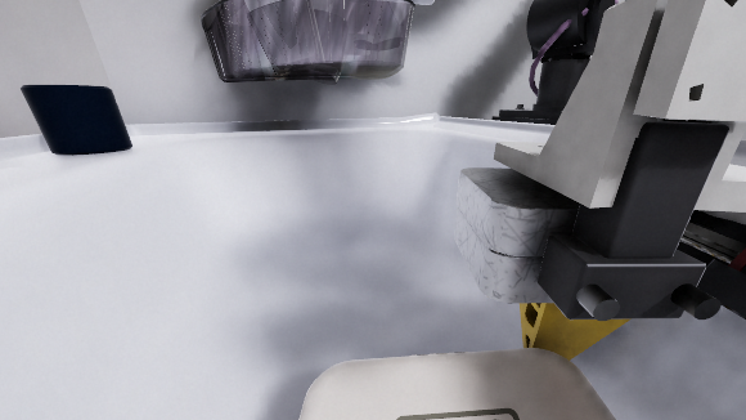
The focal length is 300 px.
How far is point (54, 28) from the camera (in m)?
0.321
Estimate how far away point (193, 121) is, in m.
0.445
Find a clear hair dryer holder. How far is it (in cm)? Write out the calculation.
Position in the image: (274, 45)
Edges: (203, 30), (408, 39)
Apparent span = √((408 − 203)² + (39 − 30)²) = 205 px
True span ≈ 23.7 cm
Depth = focal length × true span / apparent span = 300 × 23.7 / 205 = 34.7 cm
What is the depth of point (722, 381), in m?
0.132
